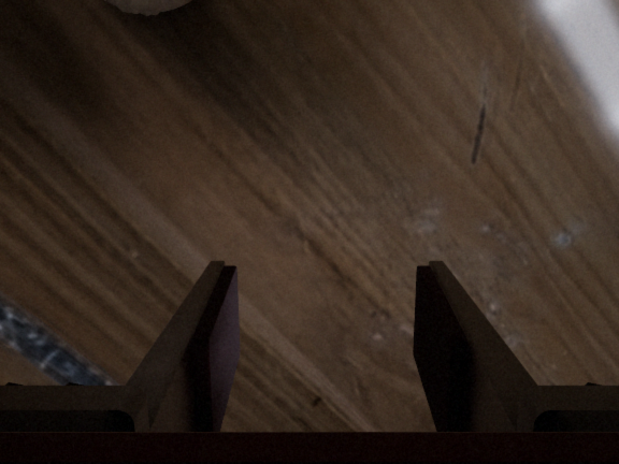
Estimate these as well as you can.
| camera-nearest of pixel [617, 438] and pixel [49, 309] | Pixel [617, 438]. |
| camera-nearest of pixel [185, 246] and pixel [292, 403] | Pixel [185, 246]. |
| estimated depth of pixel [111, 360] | 28 centimetres. |
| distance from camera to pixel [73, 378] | 29 centimetres. |
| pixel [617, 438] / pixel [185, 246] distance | 20 centimetres. |
